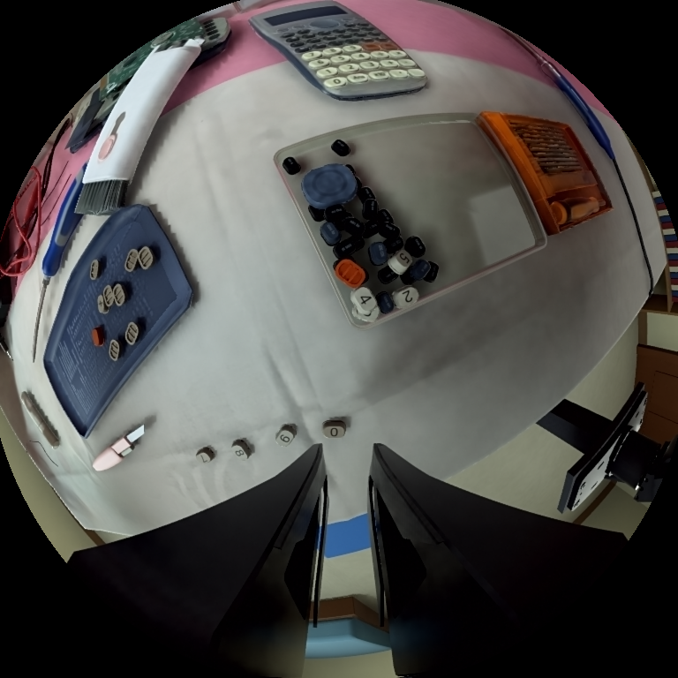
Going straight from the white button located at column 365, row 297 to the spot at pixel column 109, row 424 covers 18.1cm.
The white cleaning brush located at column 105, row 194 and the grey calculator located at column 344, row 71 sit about 14.5cm from each other.
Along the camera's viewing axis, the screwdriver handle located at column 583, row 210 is 8.5cm out.
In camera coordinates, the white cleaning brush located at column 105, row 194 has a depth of 7.0cm.
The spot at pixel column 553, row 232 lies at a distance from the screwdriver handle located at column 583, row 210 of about 3.9cm.
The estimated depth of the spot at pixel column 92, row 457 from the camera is 10.7cm.
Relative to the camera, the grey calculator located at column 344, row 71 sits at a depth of 7.4cm.
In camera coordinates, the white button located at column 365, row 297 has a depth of 9.1cm.
